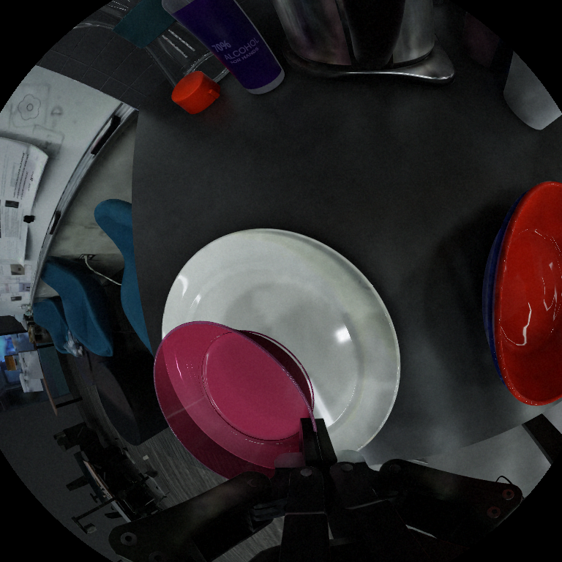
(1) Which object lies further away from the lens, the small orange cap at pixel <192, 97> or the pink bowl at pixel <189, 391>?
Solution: the small orange cap
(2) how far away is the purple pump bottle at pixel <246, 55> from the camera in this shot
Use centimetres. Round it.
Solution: 12 cm
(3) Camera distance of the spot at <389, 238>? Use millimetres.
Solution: 145 mm
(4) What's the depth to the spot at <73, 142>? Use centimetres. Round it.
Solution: 37 cm
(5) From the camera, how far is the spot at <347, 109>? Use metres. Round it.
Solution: 0.15 m
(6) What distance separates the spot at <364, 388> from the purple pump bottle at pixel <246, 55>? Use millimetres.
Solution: 291 mm
